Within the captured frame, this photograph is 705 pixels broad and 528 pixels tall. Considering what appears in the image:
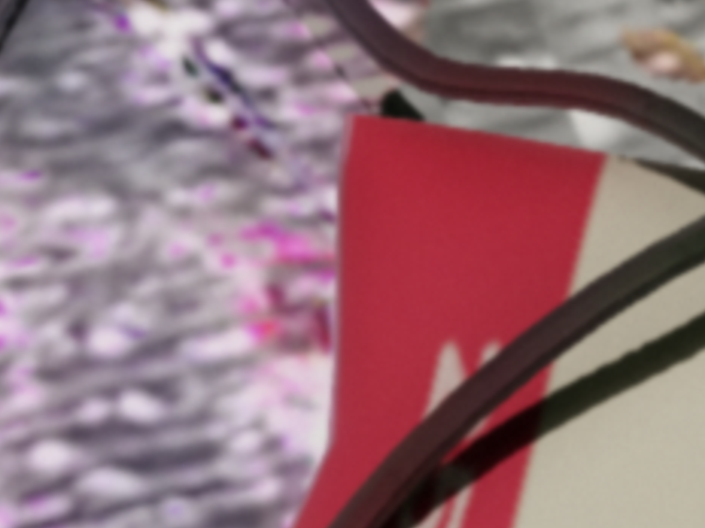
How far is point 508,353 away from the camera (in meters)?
0.650

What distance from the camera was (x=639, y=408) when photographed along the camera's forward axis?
25.98 inches

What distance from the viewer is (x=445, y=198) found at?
0.680 metres

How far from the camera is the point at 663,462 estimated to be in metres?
0.655

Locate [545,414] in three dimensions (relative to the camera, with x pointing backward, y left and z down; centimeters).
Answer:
(-66.0, -1.9, 1.5)

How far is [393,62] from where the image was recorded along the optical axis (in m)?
0.693

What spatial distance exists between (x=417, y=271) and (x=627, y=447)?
3.2 centimetres

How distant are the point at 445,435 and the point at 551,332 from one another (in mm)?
14

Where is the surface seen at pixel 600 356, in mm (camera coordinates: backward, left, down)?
(-664, -24, 9)

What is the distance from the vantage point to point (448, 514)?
0.654m

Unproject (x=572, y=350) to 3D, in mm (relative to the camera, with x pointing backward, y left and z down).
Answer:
(-665, -21, 8)

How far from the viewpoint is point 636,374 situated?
66.3 cm

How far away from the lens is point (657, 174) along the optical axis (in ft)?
2.247

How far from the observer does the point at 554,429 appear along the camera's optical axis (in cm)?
65.9
